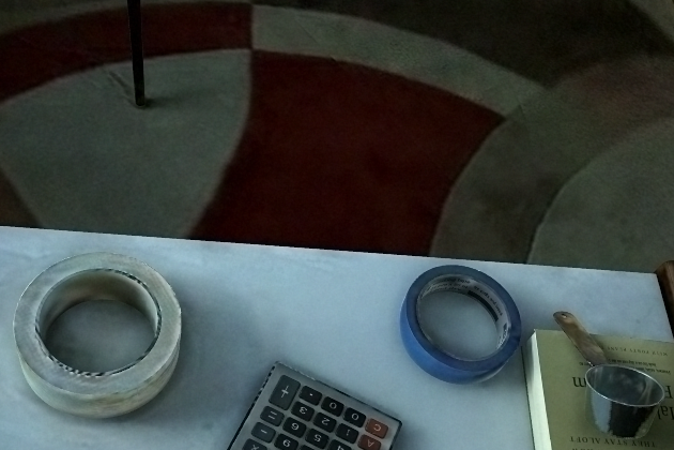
The cream tape roll at pixel (136, 389) is roughly 109 millimetres across.
To grasp the blue tape roll at pixel (445, 363), the gripper must open about 94 millimetres.
The Euclidean distance from the blue tape roll at pixel (445, 363) to the cream tape roll at pixel (136, 389) measures 226 millimetres.
